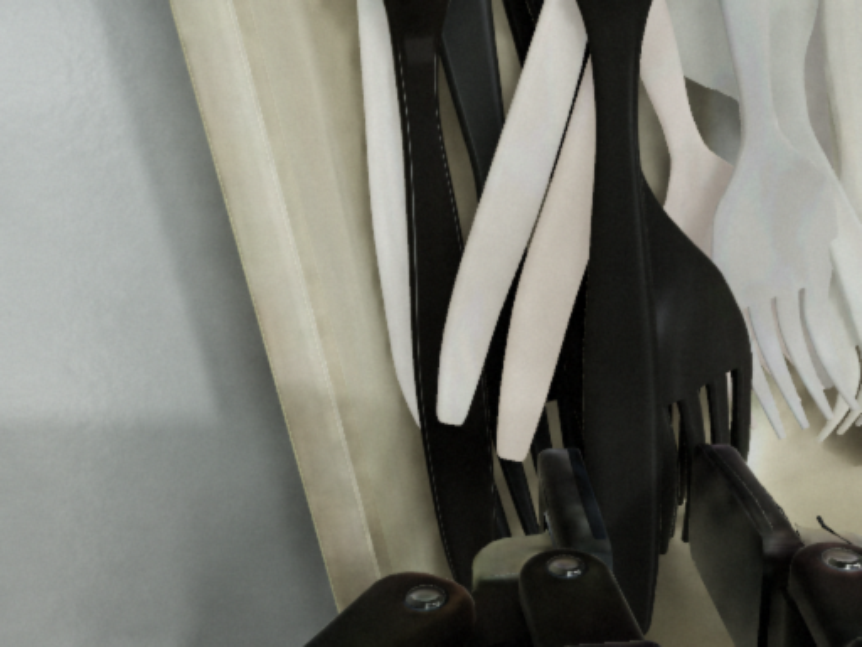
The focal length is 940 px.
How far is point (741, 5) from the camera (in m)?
0.159
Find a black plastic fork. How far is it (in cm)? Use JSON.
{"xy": [627, 435], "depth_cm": 16.6}
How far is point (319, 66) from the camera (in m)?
0.156
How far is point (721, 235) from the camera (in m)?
0.171
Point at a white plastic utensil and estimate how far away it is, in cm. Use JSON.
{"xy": [571, 204], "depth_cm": 16.3}
